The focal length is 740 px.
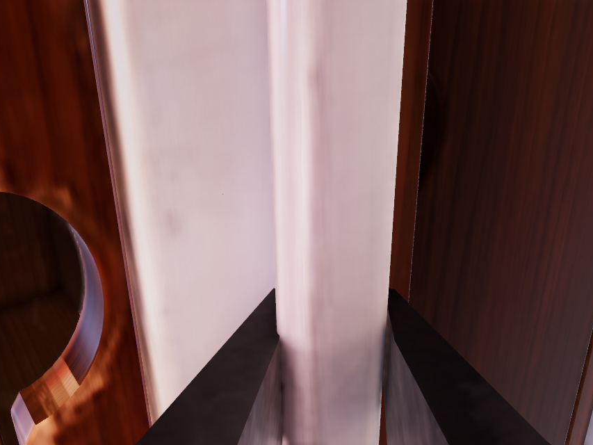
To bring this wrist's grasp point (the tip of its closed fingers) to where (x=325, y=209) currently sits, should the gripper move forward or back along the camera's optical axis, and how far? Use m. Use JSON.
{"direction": "back", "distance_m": 0.028}

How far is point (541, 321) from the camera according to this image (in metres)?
0.230

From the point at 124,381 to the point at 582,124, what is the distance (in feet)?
0.454

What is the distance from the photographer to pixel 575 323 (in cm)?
24.3

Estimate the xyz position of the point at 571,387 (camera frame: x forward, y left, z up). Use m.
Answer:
(0.262, -0.099, -0.059)

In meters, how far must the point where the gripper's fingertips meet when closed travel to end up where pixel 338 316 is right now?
0.020

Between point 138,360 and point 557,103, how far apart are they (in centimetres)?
12.4

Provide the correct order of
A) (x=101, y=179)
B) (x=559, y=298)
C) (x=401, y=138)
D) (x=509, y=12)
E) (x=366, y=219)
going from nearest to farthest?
(x=366, y=219), (x=101, y=179), (x=401, y=138), (x=509, y=12), (x=559, y=298)

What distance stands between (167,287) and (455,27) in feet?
0.274

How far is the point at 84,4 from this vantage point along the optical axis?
0.308 feet

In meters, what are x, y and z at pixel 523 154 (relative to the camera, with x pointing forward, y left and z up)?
(0.188, -0.058, 0.017)

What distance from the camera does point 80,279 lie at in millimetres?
329

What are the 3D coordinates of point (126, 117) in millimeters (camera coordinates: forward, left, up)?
(102, 23, 15)

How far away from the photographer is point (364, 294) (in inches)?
3.59

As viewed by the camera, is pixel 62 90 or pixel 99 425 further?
pixel 99 425

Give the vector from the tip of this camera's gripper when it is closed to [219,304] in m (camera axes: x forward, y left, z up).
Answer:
(0.017, 0.019, 0.001)

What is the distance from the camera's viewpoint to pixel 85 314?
0.124 m

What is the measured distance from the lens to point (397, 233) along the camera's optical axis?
0.148 m

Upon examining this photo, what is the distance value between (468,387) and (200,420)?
29mm

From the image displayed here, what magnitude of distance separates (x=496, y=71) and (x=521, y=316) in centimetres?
8.5

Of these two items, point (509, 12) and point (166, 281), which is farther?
point (509, 12)

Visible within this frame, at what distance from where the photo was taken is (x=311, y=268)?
84 mm

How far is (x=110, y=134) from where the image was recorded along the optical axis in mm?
102

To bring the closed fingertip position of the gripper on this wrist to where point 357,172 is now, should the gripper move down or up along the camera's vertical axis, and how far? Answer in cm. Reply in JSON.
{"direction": "up", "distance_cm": 2.1}

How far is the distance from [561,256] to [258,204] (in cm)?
13.1

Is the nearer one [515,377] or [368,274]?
[368,274]

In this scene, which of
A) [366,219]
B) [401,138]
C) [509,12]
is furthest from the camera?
[509,12]
